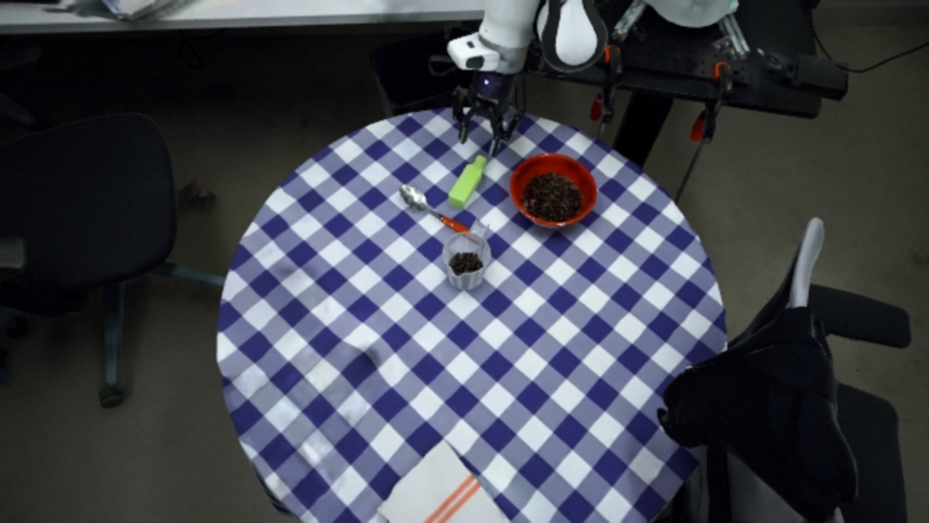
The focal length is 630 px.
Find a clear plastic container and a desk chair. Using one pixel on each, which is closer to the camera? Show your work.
Clear plastic container: pixel (476, 244), depth ≈ 112.8 cm
Desk chair: pixel (105, 170), depth ≈ 155.3 cm
Comparison: 112.8 < 155.3
Closer to the camera: clear plastic container
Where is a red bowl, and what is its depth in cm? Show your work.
Location: (558, 166)
Opposite edges: (510, 191), (596, 191)
Size in the image = 596 - 510 = 86 px
Physical size ≈ 16.2 cm
Depth = focal length · physical size / size in the image = 630 · 16.2 / 86 = 118.7 cm
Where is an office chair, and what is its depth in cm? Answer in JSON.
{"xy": [877, 324], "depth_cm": 122.8}
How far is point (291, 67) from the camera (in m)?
2.381
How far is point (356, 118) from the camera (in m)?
2.276
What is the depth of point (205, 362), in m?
1.831
